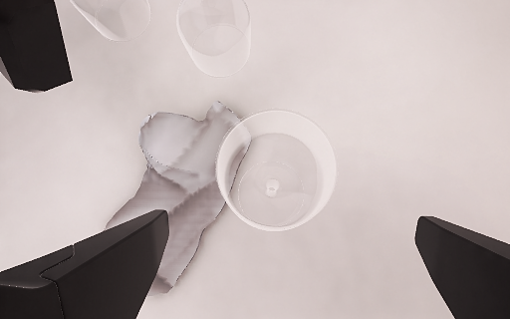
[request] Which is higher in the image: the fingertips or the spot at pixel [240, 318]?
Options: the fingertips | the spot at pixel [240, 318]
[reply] the fingertips
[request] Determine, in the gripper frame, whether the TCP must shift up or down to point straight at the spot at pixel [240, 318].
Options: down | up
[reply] down
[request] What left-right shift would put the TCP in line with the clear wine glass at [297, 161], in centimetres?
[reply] 1.0 cm right
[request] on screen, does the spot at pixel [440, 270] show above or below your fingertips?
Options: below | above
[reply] below
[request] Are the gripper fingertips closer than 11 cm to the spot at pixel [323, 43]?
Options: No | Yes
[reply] No
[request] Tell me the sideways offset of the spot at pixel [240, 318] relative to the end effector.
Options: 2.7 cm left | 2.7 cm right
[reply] 2.7 cm left
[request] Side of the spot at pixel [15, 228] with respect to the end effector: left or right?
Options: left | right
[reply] left
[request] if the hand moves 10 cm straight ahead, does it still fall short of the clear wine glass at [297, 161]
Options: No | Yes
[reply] No
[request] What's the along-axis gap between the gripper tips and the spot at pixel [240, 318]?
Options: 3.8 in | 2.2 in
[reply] 3.8 in
